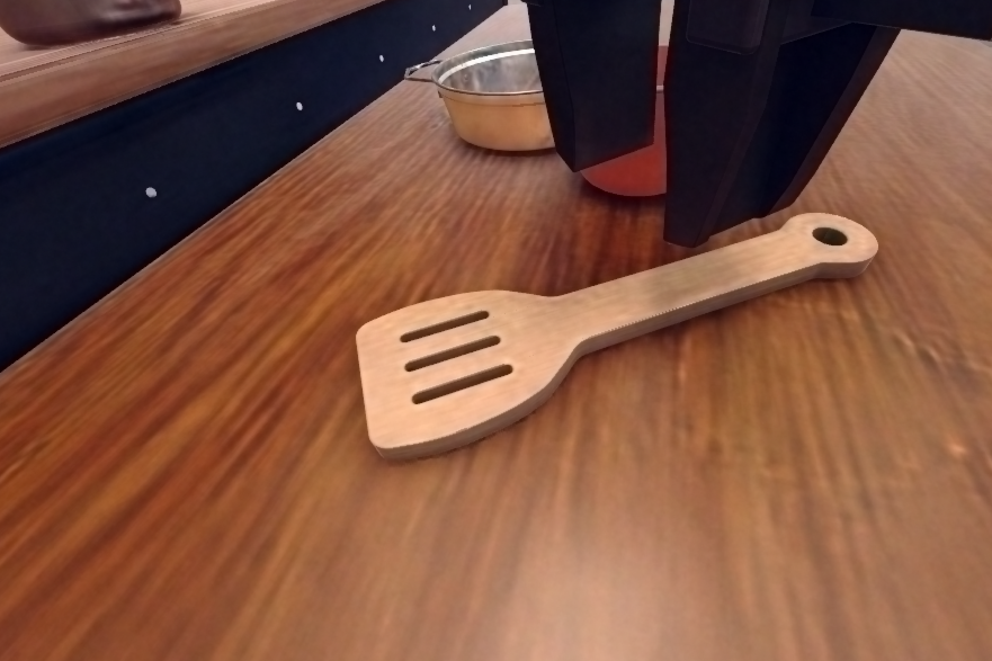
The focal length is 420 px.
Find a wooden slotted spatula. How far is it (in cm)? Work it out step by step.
Pixel: (512, 341)
Edges: (363, 396), (878, 249)
Apparent size = sqrt((878 - 363)**2 + (396 - 249)**2) = 536 px
Actual size ~ 14.6 cm
Depth = focal length * actual size / apparent size = 420 * 14.6 / 536 = 11.4 cm
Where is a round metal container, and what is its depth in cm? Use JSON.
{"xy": [508, 77], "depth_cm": 25.7}
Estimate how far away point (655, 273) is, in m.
0.120
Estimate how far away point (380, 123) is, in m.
0.258
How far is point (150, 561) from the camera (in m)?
0.084
